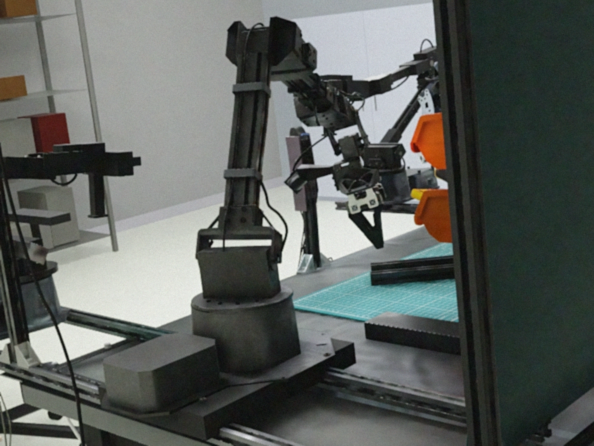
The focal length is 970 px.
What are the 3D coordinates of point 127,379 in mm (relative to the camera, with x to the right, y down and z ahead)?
(-182, 168, 1036)

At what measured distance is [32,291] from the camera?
1.47m

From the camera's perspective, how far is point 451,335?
122.1cm

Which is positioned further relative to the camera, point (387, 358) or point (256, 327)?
point (387, 358)

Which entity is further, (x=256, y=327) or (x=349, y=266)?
(x=349, y=266)

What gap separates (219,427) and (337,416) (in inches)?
5.52

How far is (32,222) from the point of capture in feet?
9.51

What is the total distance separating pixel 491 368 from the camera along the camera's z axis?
0.77m

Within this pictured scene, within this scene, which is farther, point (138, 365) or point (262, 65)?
point (262, 65)

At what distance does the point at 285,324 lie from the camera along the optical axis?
113.7 cm

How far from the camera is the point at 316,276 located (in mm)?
1678

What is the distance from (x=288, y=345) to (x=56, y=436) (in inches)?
73.32

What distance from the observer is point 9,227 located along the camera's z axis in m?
1.28

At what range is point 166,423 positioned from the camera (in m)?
1.06

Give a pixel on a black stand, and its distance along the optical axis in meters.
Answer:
(430,329), 1.253 meters

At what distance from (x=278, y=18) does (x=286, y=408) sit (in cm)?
49.0

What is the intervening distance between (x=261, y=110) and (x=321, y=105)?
11.30 inches

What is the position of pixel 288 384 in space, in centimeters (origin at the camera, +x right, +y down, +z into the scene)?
(-1.0, 18.4, 110.1)
